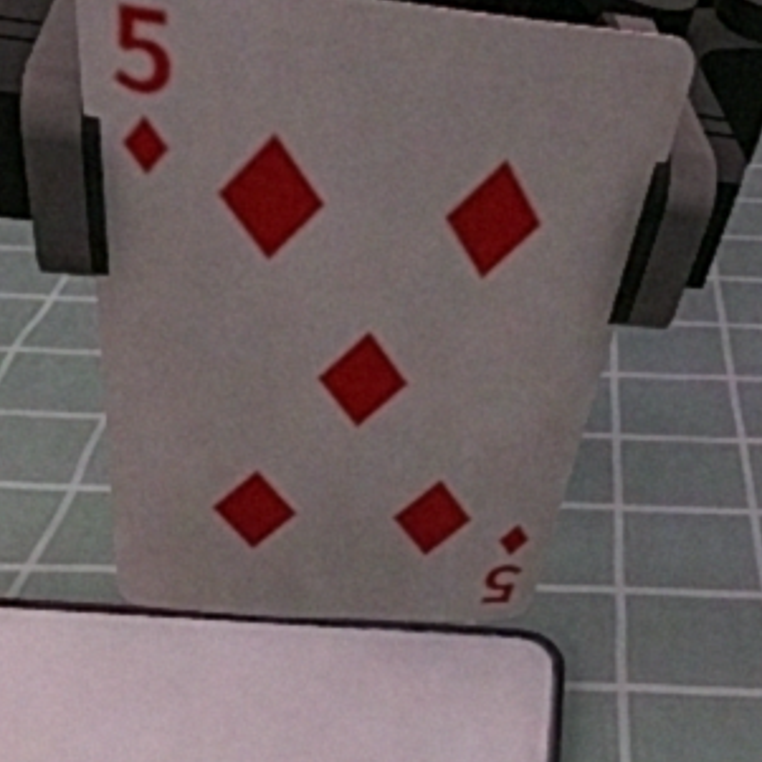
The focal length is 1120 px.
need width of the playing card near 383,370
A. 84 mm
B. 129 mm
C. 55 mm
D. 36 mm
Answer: C. 55 mm
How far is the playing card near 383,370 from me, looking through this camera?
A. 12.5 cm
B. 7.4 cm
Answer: A. 12.5 cm
